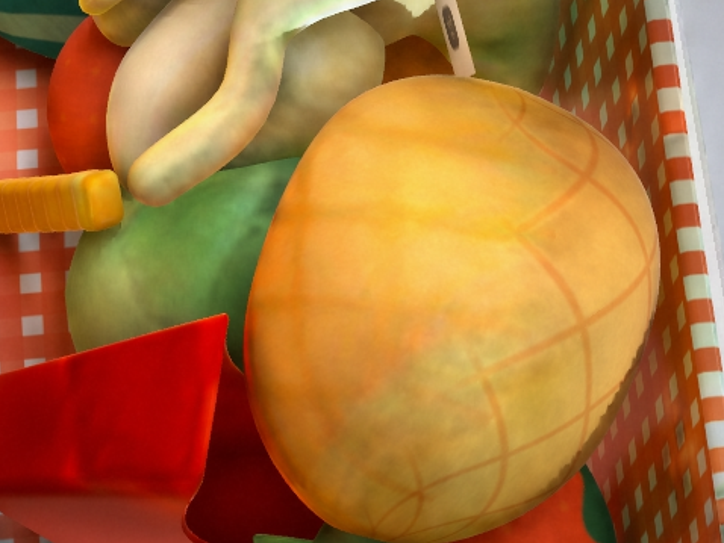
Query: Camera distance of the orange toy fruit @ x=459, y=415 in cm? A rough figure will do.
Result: 60
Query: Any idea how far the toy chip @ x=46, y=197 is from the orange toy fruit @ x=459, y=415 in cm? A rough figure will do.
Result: 13
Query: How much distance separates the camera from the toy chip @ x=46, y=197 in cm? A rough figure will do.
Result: 69
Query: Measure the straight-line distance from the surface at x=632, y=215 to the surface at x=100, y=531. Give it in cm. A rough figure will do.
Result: 13
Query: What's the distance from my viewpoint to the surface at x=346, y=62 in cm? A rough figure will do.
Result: 66
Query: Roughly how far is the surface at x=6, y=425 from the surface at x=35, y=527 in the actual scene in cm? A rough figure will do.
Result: 3
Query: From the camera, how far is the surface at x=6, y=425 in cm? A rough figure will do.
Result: 65
